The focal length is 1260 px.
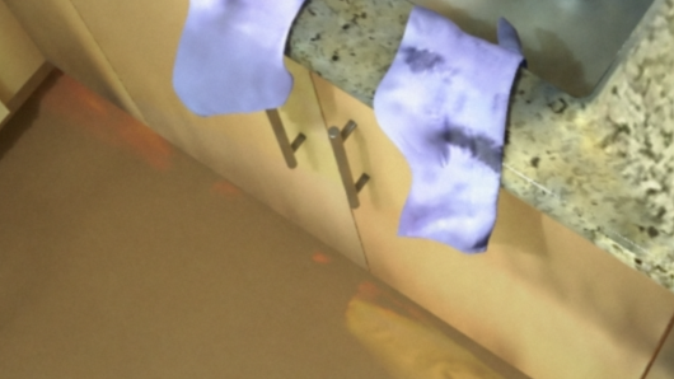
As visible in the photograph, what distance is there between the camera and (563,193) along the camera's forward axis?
0.992 metres

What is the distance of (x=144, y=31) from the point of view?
4.726 ft

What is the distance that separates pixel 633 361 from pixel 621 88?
41.3 centimetres

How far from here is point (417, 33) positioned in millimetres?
1044

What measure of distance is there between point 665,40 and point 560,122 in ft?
0.384

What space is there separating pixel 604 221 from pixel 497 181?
0.301ft

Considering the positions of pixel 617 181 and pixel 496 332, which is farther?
pixel 496 332

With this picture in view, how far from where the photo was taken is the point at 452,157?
3.342 ft

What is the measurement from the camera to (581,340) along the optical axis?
1.381m

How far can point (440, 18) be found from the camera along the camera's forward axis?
1053 millimetres

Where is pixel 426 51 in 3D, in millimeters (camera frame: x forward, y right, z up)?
(1037, 74, 114)

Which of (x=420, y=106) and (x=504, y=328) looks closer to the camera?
(x=420, y=106)

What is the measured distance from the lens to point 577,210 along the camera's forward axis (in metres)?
0.988

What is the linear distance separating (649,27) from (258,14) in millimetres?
330

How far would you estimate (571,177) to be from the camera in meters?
0.996

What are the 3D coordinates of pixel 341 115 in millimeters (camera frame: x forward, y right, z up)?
(1236, 4, 73)

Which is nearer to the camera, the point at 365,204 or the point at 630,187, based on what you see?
the point at 630,187
